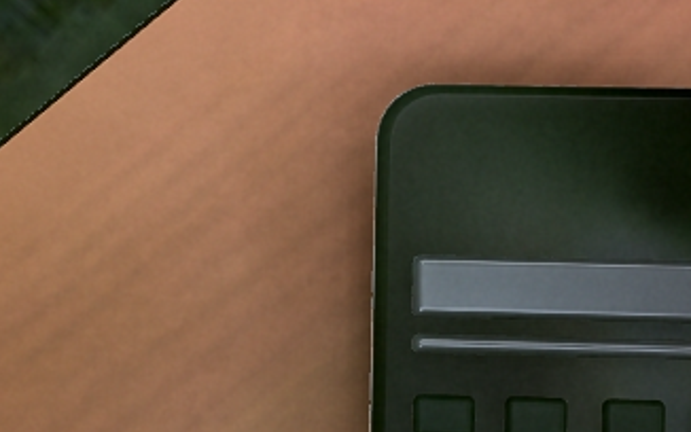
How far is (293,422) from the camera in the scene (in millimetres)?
170

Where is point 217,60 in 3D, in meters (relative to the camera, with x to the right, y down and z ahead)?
(-0.015, -0.018, 0.173)

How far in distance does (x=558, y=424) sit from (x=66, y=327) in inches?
2.26

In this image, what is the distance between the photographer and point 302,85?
0.173 m

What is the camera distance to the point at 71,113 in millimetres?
172

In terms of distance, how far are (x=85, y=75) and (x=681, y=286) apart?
0.071 metres

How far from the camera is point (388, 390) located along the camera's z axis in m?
0.153

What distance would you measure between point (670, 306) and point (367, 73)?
0.045 metres

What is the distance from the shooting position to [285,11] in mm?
173

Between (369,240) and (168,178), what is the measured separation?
0.024 m

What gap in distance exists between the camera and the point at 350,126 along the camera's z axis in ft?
0.566

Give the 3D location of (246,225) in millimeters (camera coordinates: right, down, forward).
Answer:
(-11, 1, 172)

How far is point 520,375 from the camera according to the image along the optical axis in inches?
6.02

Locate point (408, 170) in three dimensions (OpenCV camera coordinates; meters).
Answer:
(0.006, -0.005, 0.154)

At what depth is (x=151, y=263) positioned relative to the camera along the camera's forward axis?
171 millimetres

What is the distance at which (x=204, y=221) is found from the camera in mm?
172
